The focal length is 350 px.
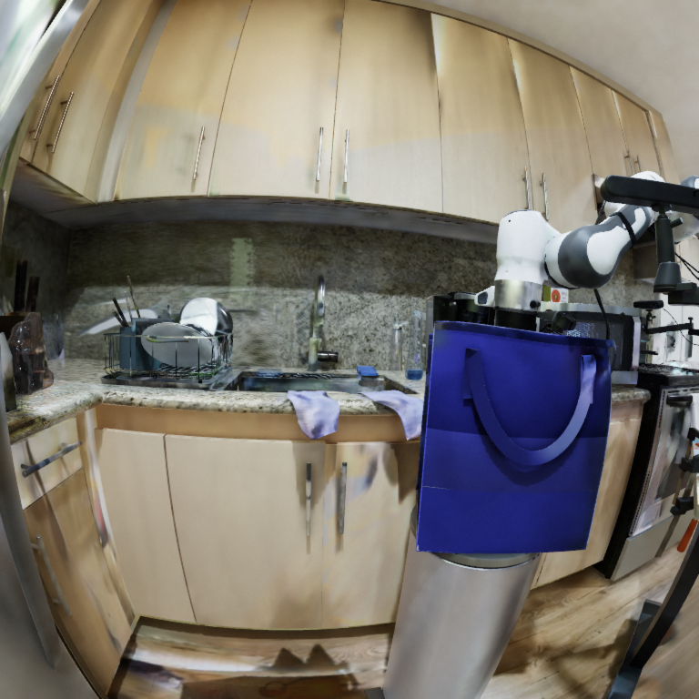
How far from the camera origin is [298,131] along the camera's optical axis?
102.8cm

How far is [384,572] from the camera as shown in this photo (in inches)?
34.73

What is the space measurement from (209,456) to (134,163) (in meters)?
1.001

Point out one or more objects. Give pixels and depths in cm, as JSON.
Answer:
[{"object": "blue bag", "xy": [547, 464], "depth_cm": 50.0}, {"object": "kitchen cabinet", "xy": [568, 164], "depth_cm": 119.8}]

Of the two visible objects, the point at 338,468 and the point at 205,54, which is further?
the point at 205,54

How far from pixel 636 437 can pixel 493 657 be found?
100.4cm

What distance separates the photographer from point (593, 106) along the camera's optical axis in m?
1.213

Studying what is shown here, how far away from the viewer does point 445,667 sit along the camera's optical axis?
20.24 inches

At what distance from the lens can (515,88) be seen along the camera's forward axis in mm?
1139

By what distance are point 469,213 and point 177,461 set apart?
3.915 feet

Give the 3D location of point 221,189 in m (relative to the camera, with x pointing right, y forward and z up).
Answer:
(-0.411, 1.007, 0.513)

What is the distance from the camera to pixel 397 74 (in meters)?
1.061

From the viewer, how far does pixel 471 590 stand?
500 mm

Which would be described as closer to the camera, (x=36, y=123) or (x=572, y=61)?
(x=36, y=123)

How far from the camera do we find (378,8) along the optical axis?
3.350 feet

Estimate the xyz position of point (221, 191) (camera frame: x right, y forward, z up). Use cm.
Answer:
(-41.0, 100.7, 50.7)

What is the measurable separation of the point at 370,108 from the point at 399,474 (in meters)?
1.196

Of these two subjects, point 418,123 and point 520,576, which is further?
point 418,123
